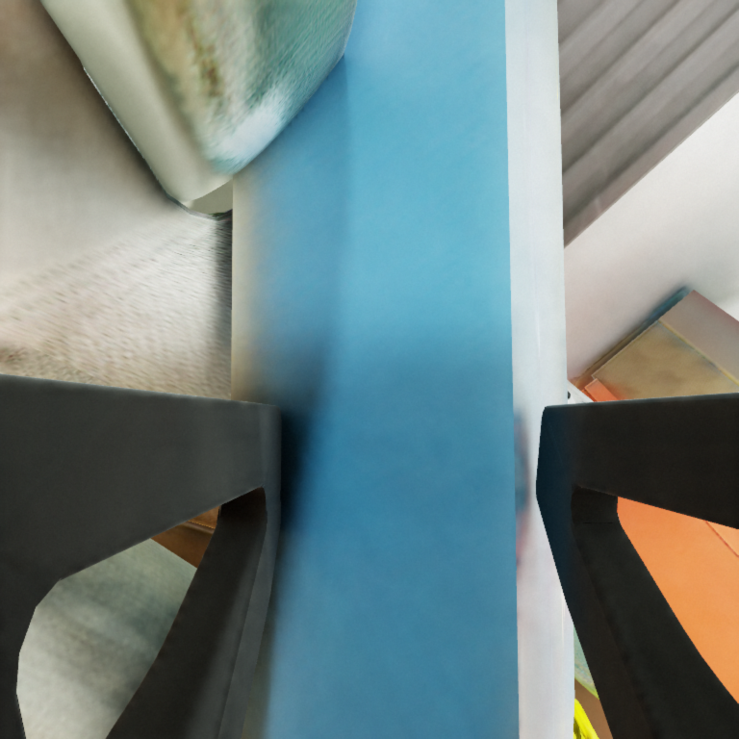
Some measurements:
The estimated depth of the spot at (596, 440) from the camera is 0.07 m.
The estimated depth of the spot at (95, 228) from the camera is 0.10 m.
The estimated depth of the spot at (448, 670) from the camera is 0.07 m.
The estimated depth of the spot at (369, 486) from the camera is 0.08 m.
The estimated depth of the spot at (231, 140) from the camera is 0.07 m.
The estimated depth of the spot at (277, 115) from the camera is 0.07 m.
